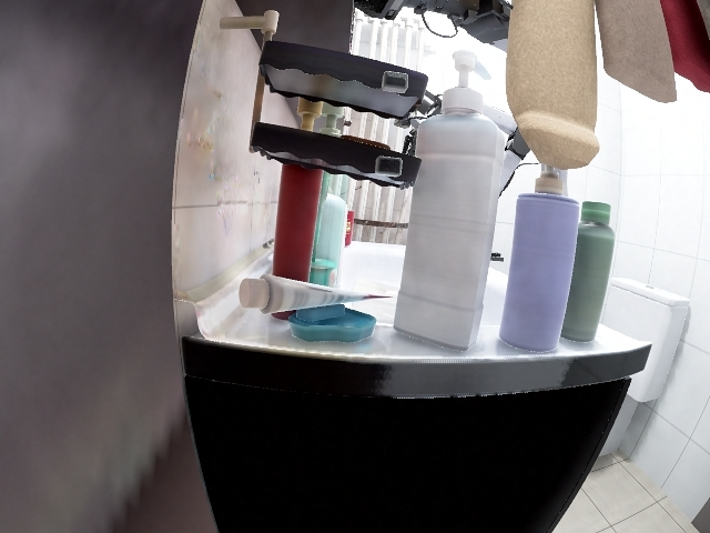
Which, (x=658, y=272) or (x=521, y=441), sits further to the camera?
(x=658, y=272)

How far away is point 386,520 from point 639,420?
1.481 meters

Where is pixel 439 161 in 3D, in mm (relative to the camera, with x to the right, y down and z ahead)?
(79, -97, 293)

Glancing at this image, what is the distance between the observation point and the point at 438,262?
0.995 feet

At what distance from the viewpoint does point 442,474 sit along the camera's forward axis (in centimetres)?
29.3

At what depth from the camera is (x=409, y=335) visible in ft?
1.076

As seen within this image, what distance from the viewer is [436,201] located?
11.79 inches

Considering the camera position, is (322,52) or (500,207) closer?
(322,52)

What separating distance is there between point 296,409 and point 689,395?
4.908 ft

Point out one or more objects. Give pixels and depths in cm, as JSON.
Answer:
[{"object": "large white pump bottle", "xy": [443, 197], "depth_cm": 29.5}, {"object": "red bottle", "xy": [302, 218], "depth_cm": 32.7}, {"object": "toothpaste tube", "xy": [282, 292], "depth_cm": 27.5}, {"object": "lilac pump bottle", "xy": [545, 305], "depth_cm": 28.8}, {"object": "hanging grayish-brown towel", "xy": [639, 33], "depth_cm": 22.9}, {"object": "black wall soap rack", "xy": [389, 94], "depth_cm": 25.0}]

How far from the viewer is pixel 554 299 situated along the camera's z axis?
0.937ft

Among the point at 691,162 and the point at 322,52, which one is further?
the point at 691,162

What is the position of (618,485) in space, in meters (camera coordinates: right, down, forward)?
(1.074, 0.893, 0.852)

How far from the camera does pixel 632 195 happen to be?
1197 millimetres

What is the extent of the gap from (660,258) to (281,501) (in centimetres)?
161.3

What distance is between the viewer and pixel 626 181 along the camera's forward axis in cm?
123.7

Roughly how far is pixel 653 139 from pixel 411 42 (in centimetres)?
118.9

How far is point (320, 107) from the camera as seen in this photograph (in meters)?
0.324
